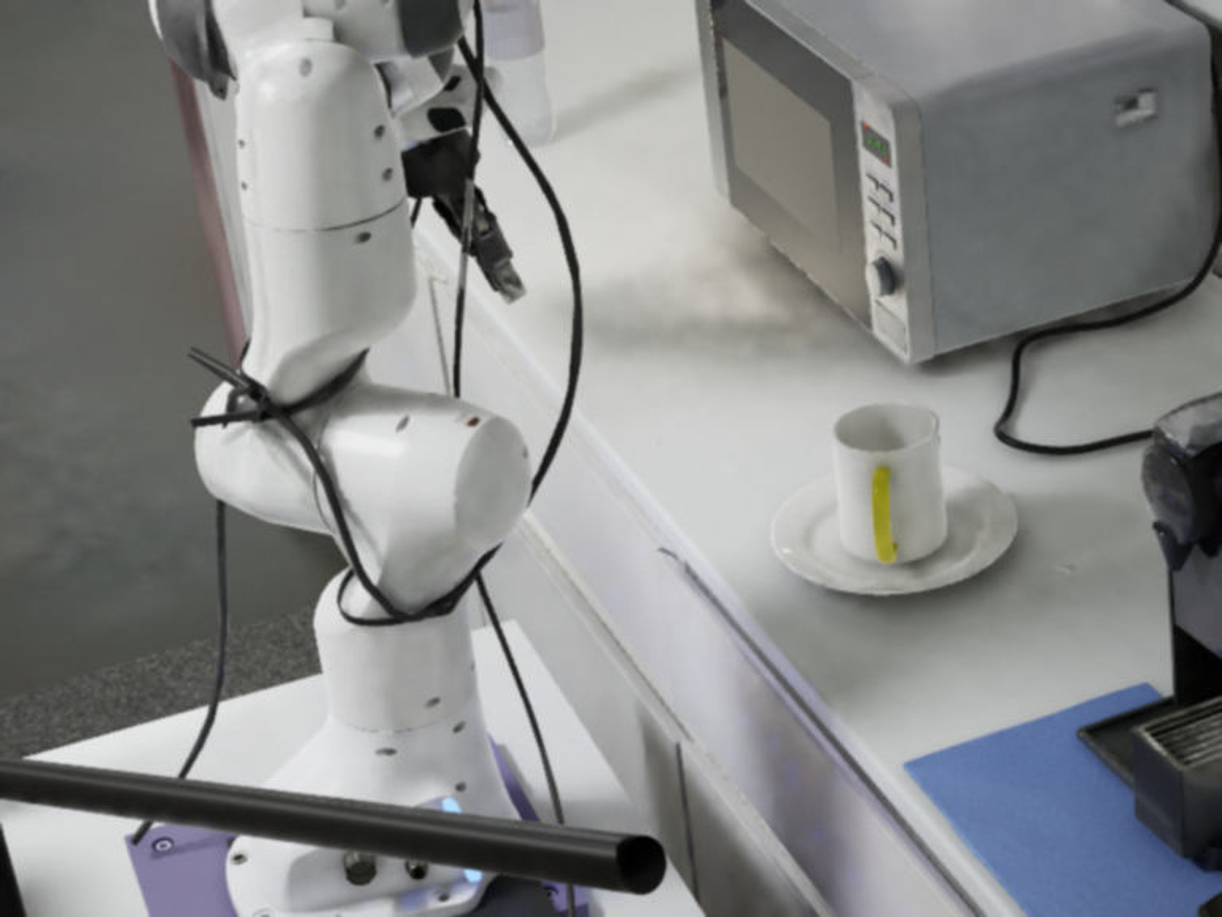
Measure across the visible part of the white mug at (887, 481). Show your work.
True span ≈ 8.0 cm
Opposite edges: (837, 485), (943, 478)
Span in pixels = sqrt((943 - 837)^2 + (485 - 478)^2) = 106 px
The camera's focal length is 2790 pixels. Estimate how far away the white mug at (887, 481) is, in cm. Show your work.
Depth = focal length * true span / span in pixels = 2790 * 8.0 / 106 = 210.6 cm
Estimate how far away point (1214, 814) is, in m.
1.758
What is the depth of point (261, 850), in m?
2.041
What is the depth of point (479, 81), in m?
1.939
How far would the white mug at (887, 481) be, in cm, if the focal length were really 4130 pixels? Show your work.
Depth = focal length * true span / span in pixels = 4130 * 8.0 / 106 = 311.7 cm
